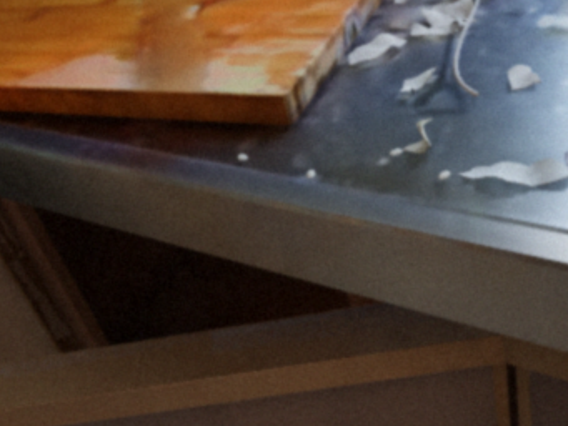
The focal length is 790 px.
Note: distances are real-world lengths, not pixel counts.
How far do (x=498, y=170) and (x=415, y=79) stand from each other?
9.1 centimetres

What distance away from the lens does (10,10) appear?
0.559 meters

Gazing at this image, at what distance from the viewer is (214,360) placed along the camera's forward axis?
0.379 metres

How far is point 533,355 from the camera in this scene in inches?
13.71

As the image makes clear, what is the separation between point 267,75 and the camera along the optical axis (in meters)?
0.399

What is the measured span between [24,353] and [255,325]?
468 mm

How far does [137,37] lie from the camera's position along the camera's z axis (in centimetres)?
47.3

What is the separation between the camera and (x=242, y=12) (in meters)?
0.465

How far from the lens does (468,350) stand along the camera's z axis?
0.357 meters

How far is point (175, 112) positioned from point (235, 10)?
88mm

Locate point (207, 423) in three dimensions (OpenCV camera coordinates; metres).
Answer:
(-0.041, 0.112, 0.414)

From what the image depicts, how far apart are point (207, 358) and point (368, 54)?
17.9 cm

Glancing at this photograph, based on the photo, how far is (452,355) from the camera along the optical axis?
1.179ft

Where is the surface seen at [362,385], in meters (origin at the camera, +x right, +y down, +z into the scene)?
(0.040, 0.087, 0.394)
